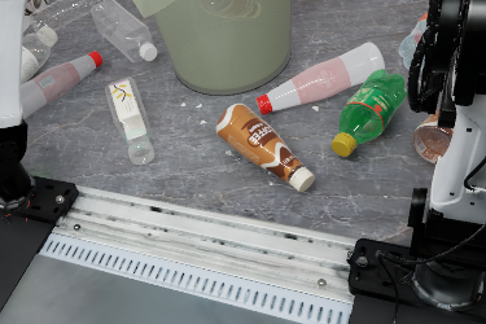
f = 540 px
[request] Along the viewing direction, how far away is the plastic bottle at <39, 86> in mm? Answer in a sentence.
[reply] The plastic bottle at <39, 86> lies at roughly 978 mm from the camera.
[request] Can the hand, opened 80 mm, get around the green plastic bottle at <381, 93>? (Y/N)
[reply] Y
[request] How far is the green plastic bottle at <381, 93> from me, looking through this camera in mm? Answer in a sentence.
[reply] Relative to the camera, the green plastic bottle at <381, 93> sits at a depth of 765 mm.
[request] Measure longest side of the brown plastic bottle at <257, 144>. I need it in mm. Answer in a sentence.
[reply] From one end to the other, the brown plastic bottle at <257, 144> is roughly 138 mm.
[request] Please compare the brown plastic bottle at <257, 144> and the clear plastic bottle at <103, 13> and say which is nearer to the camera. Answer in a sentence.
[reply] Of the brown plastic bottle at <257, 144> and the clear plastic bottle at <103, 13>, nearest the camera position is the brown plastic bottle.
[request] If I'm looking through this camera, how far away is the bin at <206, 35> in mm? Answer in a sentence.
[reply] Relative to the camera, the bin at <206, 35> sits at a depth of 825 mm.
